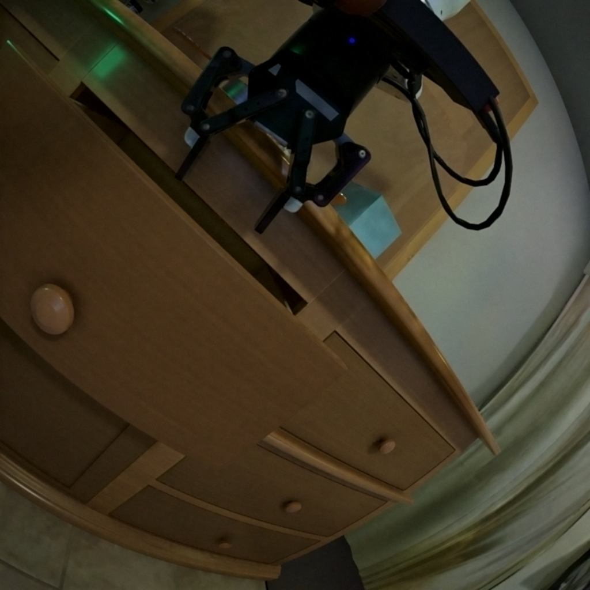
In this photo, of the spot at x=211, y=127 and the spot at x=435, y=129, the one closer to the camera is the spot at x=211, y=127.
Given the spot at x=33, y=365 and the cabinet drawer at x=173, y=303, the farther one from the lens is the spot at x=33, y=365.
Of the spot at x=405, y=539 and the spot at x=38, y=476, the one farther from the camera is the spot at x=405, y=539.
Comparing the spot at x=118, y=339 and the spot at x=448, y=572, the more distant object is the spot at x=448, y=572.
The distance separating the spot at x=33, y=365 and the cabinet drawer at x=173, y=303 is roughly 36.0 cm.
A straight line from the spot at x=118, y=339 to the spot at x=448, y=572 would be 149.5 cm long.
